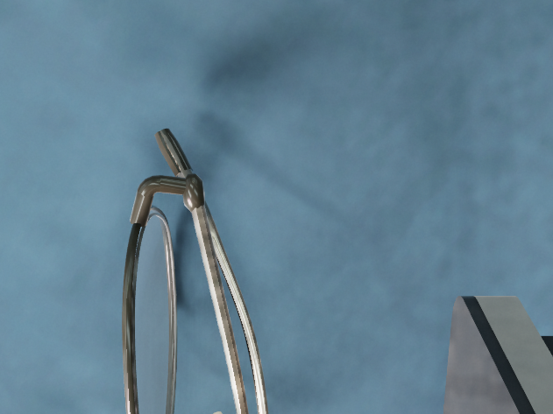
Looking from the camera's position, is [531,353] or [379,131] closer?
[531,353]

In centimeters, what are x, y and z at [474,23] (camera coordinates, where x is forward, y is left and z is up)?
(24.1, -3.6, 3.3)

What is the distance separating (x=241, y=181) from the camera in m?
0.249

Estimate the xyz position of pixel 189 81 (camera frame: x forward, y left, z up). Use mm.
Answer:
(241, 16, 23)

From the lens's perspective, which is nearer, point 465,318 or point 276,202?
point 465,318

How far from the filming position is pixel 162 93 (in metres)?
0.241

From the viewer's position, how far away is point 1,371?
0.259 m

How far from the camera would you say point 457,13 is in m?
0.240

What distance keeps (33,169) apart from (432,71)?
0.249ft

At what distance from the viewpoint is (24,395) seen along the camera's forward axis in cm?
26.1

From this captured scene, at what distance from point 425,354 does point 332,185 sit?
0.041m

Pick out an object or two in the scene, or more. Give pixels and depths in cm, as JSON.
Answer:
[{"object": "glasses", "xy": [140, 339], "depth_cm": 23.7}]

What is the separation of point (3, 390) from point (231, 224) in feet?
0.190

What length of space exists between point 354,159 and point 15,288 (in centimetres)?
7.0

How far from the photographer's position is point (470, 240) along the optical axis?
0.841 feet

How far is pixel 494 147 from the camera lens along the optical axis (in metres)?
0.250

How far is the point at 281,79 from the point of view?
242 millimetres
